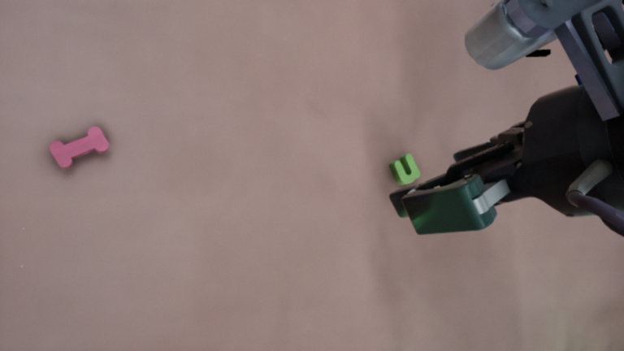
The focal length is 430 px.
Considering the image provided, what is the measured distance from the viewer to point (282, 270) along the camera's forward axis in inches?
12.83

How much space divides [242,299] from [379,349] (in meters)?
0.13

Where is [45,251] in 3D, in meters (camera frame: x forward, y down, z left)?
(0.261, 0.047, 0.163)

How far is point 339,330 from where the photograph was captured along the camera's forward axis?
340 millimetres

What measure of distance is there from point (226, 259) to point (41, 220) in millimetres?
119

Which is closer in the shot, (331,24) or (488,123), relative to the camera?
(331,24)

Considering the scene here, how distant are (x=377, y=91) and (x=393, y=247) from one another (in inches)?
5.56

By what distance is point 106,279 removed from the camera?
273 mm

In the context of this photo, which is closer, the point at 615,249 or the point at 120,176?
the point at 120,176

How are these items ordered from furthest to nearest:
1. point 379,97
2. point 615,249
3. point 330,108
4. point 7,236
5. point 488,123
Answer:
point 615,249 → point 488,123 → point 379,97 → point 330,108 → point 7,236

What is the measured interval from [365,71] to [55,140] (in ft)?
0.82

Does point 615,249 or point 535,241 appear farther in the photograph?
point 615,249

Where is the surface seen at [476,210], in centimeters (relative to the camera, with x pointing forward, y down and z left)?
(23.5, 2.0, -9.1)

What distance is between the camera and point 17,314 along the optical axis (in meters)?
0.25

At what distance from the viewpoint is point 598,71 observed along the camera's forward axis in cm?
19.0

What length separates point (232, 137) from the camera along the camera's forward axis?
323mm

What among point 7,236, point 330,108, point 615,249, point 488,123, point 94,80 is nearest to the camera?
point 7,236

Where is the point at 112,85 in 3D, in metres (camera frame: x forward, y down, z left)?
(0.290, -0.061, 0.136)

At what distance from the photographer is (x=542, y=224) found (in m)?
0.46

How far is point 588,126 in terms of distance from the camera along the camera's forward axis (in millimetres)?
204

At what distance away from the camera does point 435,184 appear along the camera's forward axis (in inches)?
11.32

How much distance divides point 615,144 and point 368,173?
200 mm

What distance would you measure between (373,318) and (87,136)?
0.26 meters
